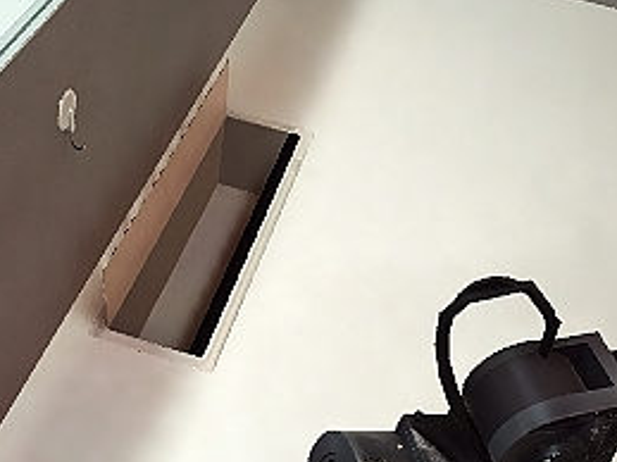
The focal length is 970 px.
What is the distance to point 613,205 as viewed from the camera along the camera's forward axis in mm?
1158

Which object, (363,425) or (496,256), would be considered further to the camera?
(496,256)

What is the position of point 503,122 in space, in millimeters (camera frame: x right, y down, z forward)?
(249, -138, 1251)

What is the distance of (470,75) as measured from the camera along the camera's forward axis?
1322 millimetres

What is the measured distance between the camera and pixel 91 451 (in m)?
0.806

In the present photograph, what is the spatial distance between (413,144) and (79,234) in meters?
0.483

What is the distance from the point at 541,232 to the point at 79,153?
55.2 cm

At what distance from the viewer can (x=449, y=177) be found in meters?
1.152

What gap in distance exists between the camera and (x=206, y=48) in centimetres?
112.9

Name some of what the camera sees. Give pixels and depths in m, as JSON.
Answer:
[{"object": "cable hatch lid", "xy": [129, 248], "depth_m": 0.914}]

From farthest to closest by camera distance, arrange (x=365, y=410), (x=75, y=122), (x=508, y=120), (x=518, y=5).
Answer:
(x=518, y=5)
(x=508, y=120)
(x=365, y=410)
(x=75, y=122)

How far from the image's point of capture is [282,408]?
86.9cm

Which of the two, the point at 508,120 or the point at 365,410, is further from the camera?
the point at 508,120

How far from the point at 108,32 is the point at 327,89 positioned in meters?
0.500

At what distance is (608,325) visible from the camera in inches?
39.81

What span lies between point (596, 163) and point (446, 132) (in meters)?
0.189

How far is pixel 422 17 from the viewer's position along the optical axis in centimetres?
141.5

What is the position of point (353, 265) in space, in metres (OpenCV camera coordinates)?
(0.047, 0.037, 1.019)
